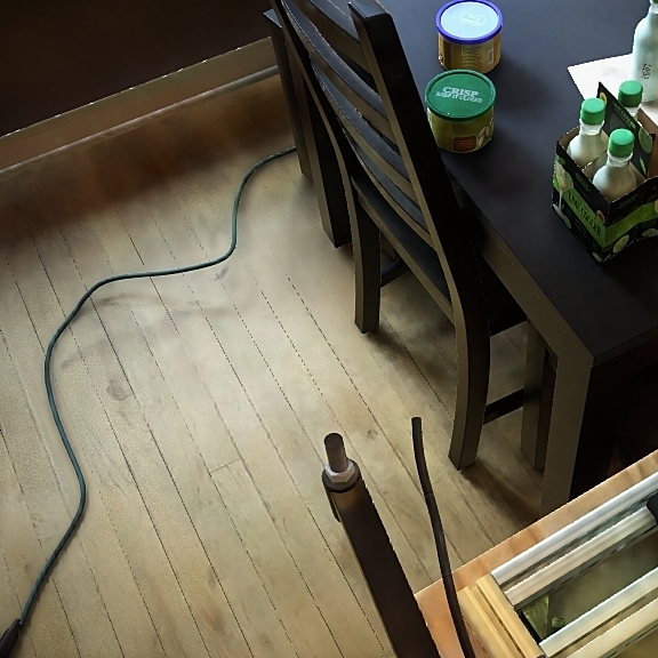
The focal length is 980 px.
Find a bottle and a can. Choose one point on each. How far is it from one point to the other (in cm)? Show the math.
Bottle: at (643, 62), depth ≈ 122.5 cm
Can: at (460, 55), depth ≈ 128.8 cm
Difference in the image plane ≈ 22.9 cm
Depth difference = 128.8 − 122.5 = 6.3 cm
Straight-line distance = √(difference in the image plane² + depth difference²) = √(22.9² + 6.3²) = 23.8 cm
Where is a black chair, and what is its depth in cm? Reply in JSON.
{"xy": [420, 225], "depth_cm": 137.0}
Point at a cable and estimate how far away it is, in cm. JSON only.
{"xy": [5, 651], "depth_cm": 162.6}
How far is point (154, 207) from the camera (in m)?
2.213
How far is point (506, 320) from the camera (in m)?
1.508
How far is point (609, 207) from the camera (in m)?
1.038
